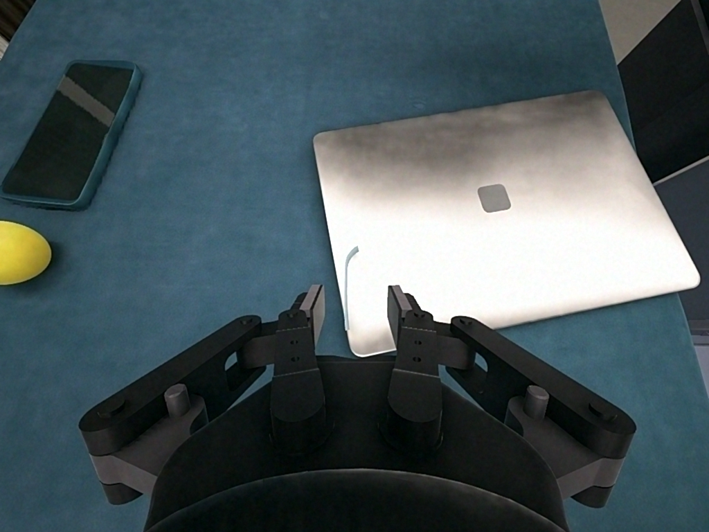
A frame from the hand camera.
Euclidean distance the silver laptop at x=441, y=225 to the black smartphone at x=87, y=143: 0.350 m
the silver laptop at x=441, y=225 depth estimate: 0.223 m
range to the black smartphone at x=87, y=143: 0.249 m
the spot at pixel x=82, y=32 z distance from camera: 0.300 m
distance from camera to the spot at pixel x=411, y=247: 0.218 m
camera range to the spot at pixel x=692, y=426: 0.195 m
